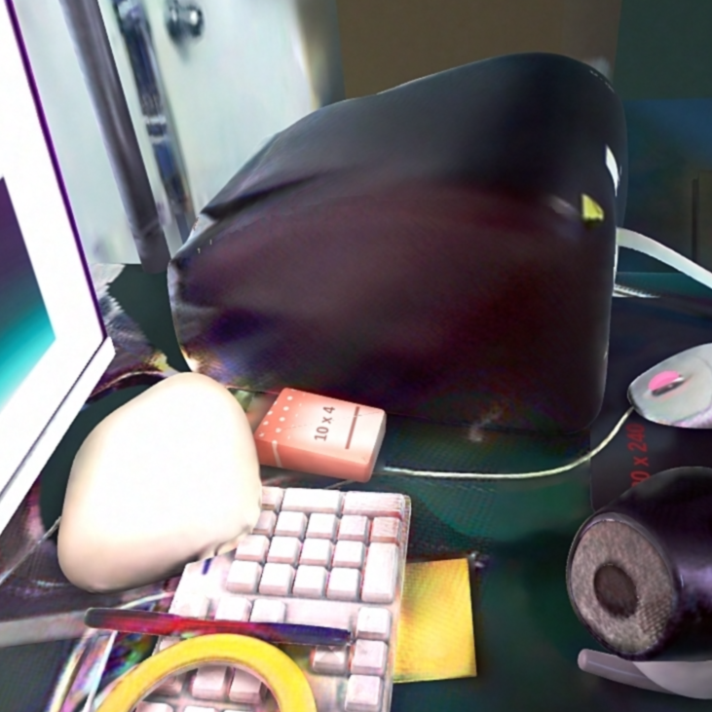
The yellow tape ring located at (x=186, y=654) from the black rounded case located at (x=457, y=292), distance?
24.5 cm
Of the spot at pixel (x=153, y=565) and the yellow tape ring located at (x=186, y=654), which has the smaller depth?
the yellow tape ring located at (x=186, y=654)
Okay, the spot at pixel (x=49, y=622) versus the spot at pixel (x=466, y=99): which one's closer to the camera?
the spot at pixel (x=49, y=622)
Tell me the distance from the viewpoint to the black rounded case located at (x=457, y=292).
45.2 cm
